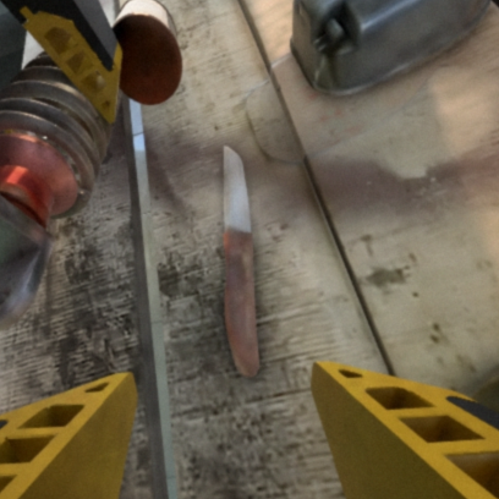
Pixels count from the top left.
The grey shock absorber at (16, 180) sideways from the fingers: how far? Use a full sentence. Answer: To line the gripper up with the grey shock absorber at (16, 180), it needs to move 3.3 inches left.
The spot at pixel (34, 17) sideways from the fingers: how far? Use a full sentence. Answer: To line the gripper up with the spot at pixel (34, 17), it needs to move 3.1 inches left.
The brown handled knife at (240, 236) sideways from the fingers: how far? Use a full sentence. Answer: To line the gripper up with the brown handled knife at (240, 236), it needs to move 0.7 inches right.
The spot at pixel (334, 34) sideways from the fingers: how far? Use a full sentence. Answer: To line the gripper up with the spot at pixel (334, 34), it needs to move 3.1 inches right.
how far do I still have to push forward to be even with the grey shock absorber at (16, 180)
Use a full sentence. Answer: Looking down the gripper's axis, the fingertips are behind the grey shock absorber at (16, 180) by 1.9 inches.
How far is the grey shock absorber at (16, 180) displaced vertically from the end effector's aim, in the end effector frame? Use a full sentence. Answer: The vertical component of the grey shock absorber at (16, 180)'s offset from the gripper axis, in the wrist image, is 2.5 inches up.
